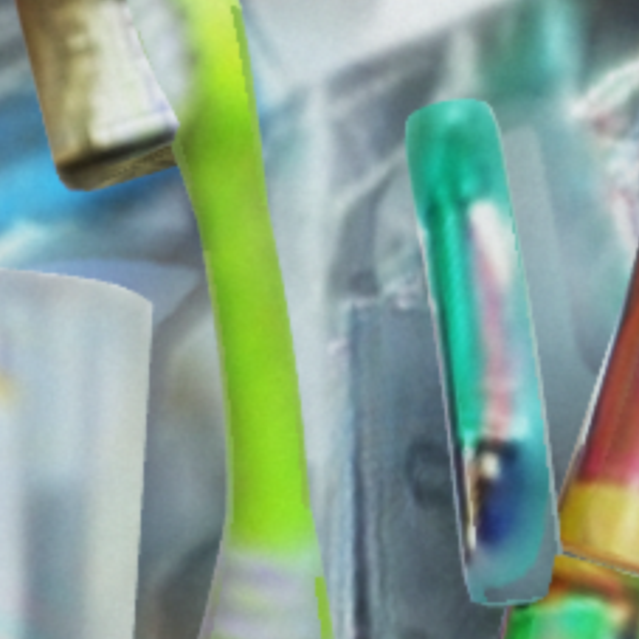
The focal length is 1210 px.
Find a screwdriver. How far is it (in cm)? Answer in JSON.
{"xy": [468, 251], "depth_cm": 16.4}
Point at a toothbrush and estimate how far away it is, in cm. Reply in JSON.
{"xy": [119, 97], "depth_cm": 10.9}
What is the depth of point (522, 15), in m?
0.184
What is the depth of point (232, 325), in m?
0.108
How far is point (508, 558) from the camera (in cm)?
16.0
